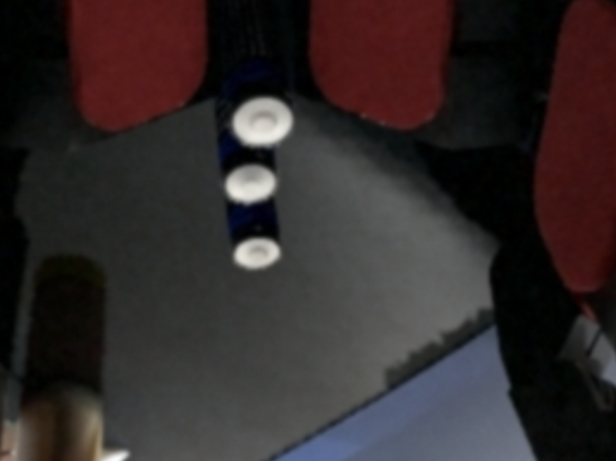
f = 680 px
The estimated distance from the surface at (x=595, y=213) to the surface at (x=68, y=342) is 25.2 centimetres.
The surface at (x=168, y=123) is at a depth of 20.3 centimetres.
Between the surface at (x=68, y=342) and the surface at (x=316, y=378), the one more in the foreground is the surface at (x=68, y=342).
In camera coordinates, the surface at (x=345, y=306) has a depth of 28.8 centimetres.
